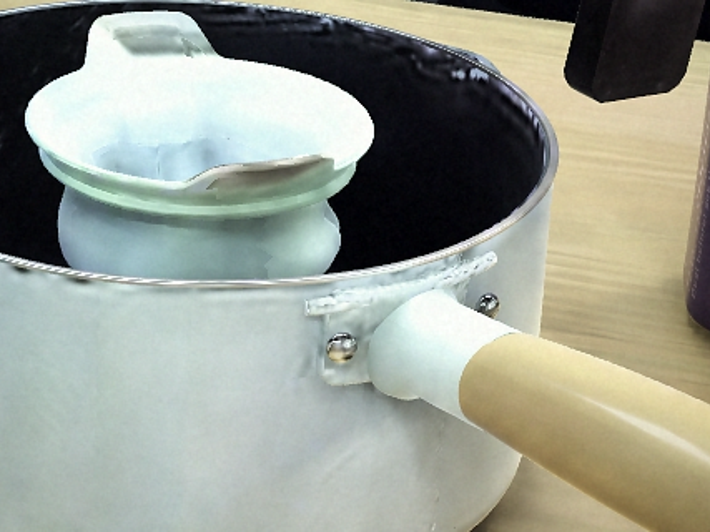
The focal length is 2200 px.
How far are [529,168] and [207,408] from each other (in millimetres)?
118

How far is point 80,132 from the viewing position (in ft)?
1.644

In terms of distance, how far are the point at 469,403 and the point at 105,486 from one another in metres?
0.079

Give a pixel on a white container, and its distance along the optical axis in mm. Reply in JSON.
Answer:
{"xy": [261, 145], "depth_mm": 514}

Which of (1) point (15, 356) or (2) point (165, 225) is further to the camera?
(2) point (165, 225)

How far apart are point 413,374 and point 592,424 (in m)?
0.052

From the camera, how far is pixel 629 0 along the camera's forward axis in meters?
0.329

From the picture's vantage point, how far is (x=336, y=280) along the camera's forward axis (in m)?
0.424

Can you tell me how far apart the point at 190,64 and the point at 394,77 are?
0.195ft

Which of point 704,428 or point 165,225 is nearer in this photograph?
point 704,428

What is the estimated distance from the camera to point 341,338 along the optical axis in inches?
16.68

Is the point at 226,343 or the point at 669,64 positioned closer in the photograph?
the point at 669,64

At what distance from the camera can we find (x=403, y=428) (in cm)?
44.9

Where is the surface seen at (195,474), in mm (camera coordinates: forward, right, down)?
(436, -32, 41)

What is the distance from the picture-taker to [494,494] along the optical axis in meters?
0.488

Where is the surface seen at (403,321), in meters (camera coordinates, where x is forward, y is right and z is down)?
(0.427, 0.009, 0.011)

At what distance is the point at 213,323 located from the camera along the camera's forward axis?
0.422 metres

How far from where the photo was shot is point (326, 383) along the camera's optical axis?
43.4 centimetres
